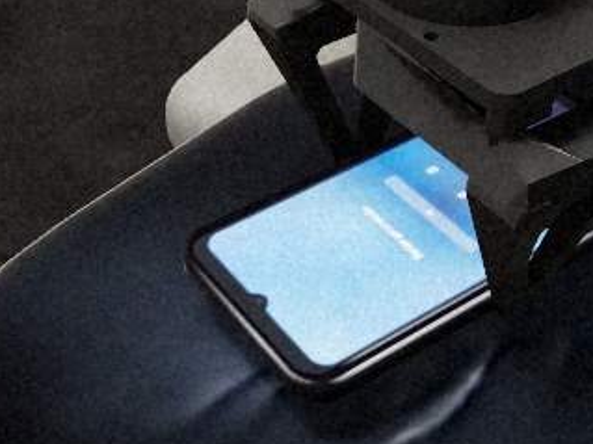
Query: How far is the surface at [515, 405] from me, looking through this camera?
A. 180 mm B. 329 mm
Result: B
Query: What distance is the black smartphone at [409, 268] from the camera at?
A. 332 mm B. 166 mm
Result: A
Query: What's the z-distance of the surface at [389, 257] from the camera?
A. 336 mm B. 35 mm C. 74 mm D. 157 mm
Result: A
